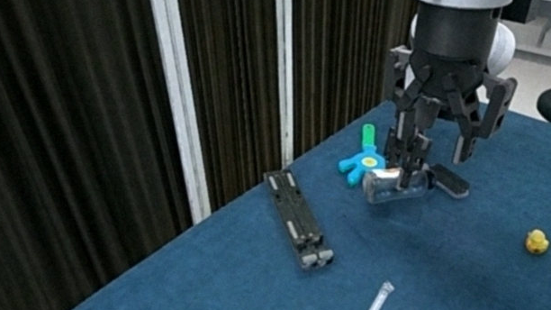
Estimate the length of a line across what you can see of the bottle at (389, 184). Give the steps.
True span ≈ 12.1 cm
Opposite edges: (362, 188), (427, 180)
Apparent span = √((427 - 362)² + (188 - 180)²) = 65 px
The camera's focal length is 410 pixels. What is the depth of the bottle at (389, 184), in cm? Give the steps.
Depth = focal length · true span / apparent span = 410 · 12.1 / 65 = 76.3 cm
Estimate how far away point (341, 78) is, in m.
1.591
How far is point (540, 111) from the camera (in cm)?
187.0
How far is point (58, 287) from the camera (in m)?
0.808
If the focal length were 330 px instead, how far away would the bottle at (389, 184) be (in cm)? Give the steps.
Depth = focal length · true span / apparent span = 330 · 12.1 / 65 = 61.4 cm
